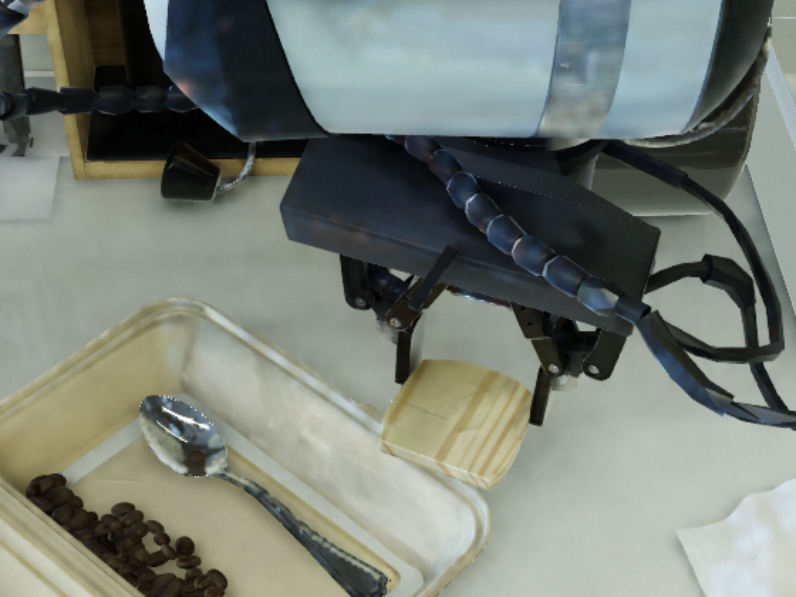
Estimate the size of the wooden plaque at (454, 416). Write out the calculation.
Actual size ≈ 6.5 cm
Edges: (395, 395), (521, 441)
Size in the image = sqrt((521 - 395)^2 + (441 - 395)^2) = 134 px
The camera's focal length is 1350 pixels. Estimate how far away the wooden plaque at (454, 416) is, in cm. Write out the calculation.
Distance from the camera = focal length * actual size / size in the image = 1350 * 6.5 / 134 = 65.5 cm
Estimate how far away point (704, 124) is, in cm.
76.1
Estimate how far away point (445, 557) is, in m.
0.671
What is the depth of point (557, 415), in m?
0.760
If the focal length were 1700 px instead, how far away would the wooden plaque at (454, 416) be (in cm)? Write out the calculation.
Distance from the camera = focal length * actual size / size in the image = 1700 * 6.5 / 134 = 82.5 cm
